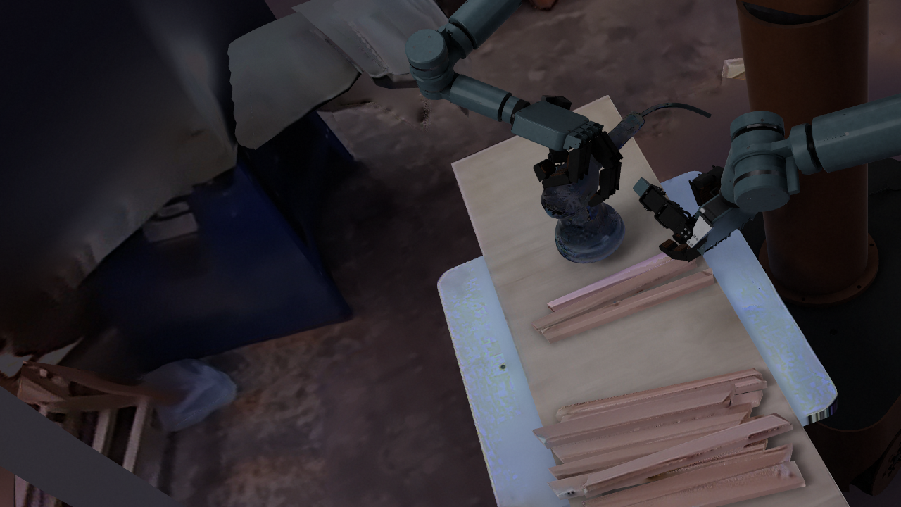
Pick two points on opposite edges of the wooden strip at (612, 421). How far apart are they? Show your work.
True span: about 28.3 cm
Endpoints: (537, 439), (734, 394)
Span in pixels = sqrt((734 - 537)^2 + (439 - 394)^2) = 202 px
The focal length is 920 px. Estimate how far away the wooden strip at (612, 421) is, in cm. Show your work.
Depth = focal length * true span / span in pixels = 920 * 28.3 / 202 = 128.9 cm
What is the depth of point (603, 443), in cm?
131.0
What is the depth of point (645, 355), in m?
1.397
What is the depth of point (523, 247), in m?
1.610
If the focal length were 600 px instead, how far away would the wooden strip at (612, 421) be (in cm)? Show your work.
Depth = focal length * true span / span in pixels = 600 * 28.3 / 202 = 84.1 cm
